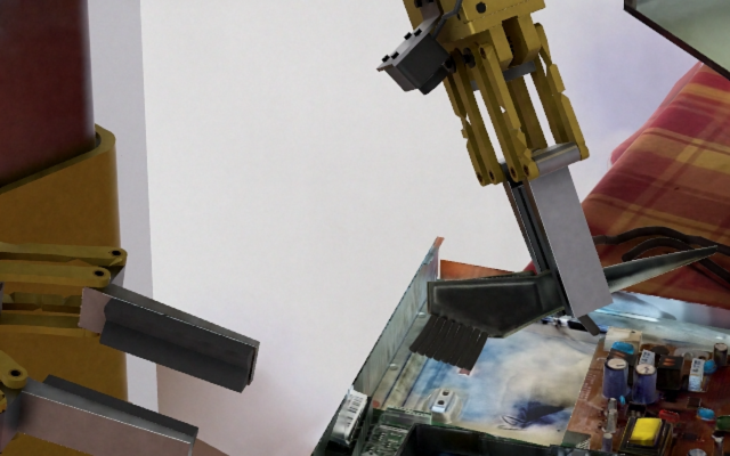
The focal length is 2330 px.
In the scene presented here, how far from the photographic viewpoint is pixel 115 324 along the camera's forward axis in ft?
3.325

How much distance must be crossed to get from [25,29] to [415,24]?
239 mm

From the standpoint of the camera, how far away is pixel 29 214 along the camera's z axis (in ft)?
4.305

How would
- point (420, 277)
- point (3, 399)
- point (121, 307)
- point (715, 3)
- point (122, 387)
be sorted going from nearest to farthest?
1. point (3, 399)
2. point (121, 307)
3. point (420, 277)
4. point (715, 3)
5. point (122, 387)

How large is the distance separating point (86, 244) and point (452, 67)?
1.006ft

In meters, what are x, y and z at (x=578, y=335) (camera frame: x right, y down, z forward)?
(0.112, 0.057, 1.222)

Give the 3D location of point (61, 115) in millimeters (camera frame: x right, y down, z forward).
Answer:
(-171, -63, 1314)

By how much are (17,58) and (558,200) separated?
33.1 centimetres

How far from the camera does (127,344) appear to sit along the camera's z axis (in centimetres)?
101.2

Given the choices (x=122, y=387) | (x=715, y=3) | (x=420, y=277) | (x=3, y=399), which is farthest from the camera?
(x=122, y=387)

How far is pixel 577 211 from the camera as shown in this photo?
1.125 meters

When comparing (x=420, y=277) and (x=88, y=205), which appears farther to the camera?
(x=88, y=205)

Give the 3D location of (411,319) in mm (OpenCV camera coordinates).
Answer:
(24, 48, 1222)

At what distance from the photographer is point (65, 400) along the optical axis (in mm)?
945

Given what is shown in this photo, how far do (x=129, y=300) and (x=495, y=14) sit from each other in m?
0.225

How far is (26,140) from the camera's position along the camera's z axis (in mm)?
1302

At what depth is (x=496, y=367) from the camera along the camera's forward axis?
1.197 meters

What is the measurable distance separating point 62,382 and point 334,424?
0.188 meters

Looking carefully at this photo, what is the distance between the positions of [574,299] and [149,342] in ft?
0.745

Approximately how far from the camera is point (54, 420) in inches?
37.38

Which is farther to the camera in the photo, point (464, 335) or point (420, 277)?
point (420, 277)

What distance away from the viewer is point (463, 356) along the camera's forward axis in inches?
44.07

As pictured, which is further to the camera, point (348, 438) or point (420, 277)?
point (420, 277)
